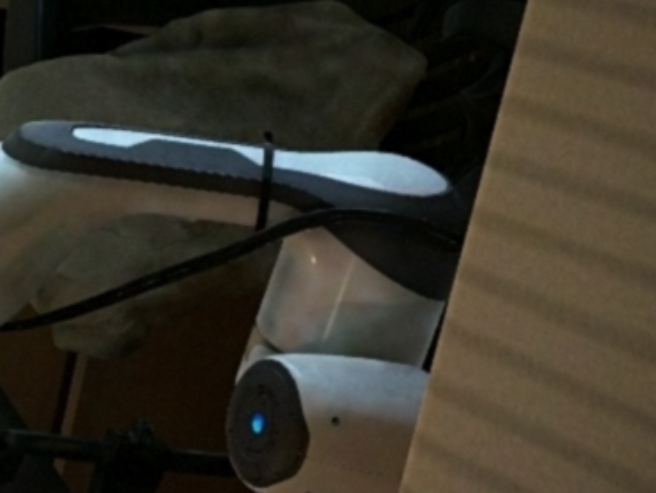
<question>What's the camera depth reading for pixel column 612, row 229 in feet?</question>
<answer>Roughly 4.1 feet.</answer>
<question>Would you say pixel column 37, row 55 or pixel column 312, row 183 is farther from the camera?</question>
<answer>Pixel column 37, row 55, it's more distant.</answer>
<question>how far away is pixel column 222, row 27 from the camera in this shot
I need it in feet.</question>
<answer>Depth: 9.0 feet.</answer>
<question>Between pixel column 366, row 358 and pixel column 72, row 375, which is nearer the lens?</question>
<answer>That's pixel column 366, row 358.</answer>
